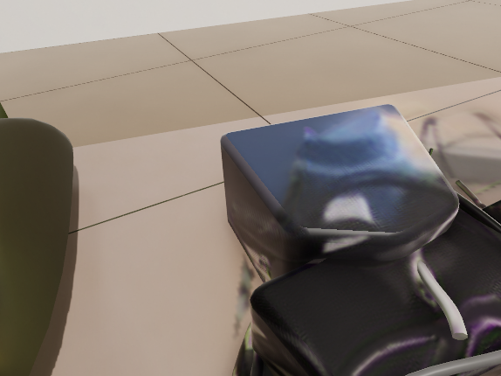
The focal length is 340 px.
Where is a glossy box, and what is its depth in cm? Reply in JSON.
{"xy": [346, 189], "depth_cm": 20.5}
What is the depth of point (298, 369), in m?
0.157
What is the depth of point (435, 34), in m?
0.702
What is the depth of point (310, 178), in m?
0.215
